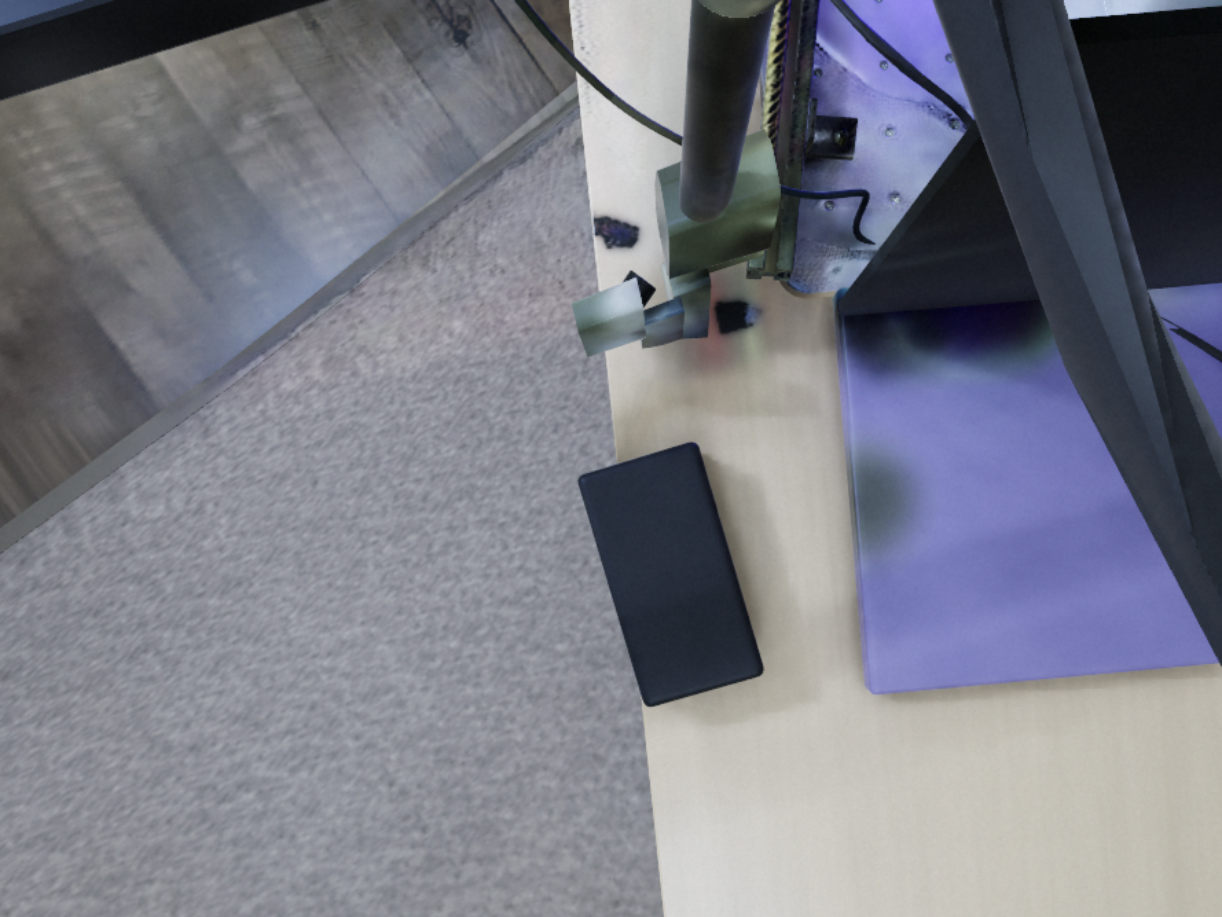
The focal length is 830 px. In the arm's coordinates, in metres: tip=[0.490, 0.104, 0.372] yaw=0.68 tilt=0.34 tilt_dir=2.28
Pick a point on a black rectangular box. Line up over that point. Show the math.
Black rectangular box: pixel (649, 529)
Spot straight below the gripper: (650, 621)
Offset right in the picture ≈ 0.000 m
Offset up in the picture ≈ 0.054 m
Picture right, in the arm's axes = (cos(yaw), sin(yaw)) = (cos(0.68), sin(0.68)) = (0.778, 0.629)
Picture up, in the arm's axes = (-sin(yaw), cos(yaw)) = (-0.629, 0.778)
Move = offset right × picture right + offset up × picture up = 0.000 × (0.778, 0.629) + 0.054 × (-0.629, 0.778) = (-0.034, 0.042) m
New position = tip + move = (0.490, 0.104) + (-0.034, 0.042) = (0.456, 0.146) m
Length of the move = √((-0.034)² + 0.042²) = 0.054 m
Already lined up (within 0.02 m)? 0.054 ≥ 0.02, so no
